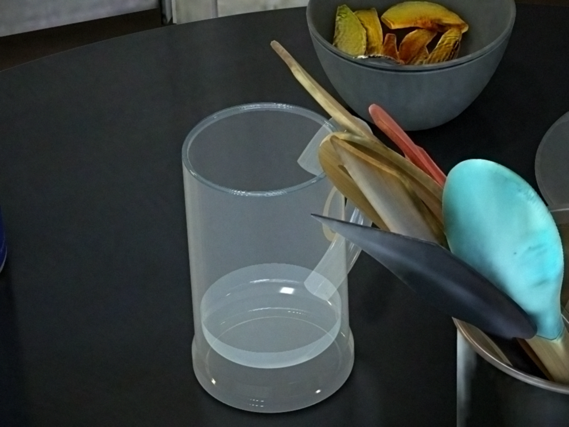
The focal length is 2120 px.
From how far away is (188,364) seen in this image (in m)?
1.223

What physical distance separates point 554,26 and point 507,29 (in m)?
0.144

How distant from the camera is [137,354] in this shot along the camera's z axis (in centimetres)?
123.2

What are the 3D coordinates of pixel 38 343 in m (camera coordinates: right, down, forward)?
(-0.144, 0.076, 1.244)

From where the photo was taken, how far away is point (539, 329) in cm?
92.9

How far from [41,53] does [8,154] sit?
1546mm

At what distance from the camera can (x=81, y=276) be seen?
129.3 centimetres

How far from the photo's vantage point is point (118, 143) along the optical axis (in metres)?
1.407

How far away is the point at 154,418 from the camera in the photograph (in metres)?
1.187

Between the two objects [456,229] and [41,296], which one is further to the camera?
[41,296]

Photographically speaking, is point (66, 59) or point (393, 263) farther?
point (66, 59)

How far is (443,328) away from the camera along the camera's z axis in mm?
1241

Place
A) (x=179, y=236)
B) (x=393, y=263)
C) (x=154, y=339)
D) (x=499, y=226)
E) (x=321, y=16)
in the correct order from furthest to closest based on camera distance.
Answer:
(x=321, y=16) > (x=179, y=236) > (x=154, y=339) > (x=393, y=263) > (x=499, y=226)

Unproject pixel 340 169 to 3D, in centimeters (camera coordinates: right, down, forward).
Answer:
(2.6, -2.0, 97.4)

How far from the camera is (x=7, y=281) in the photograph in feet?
4.240

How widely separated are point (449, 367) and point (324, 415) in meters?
0.081

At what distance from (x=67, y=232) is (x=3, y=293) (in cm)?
6.9
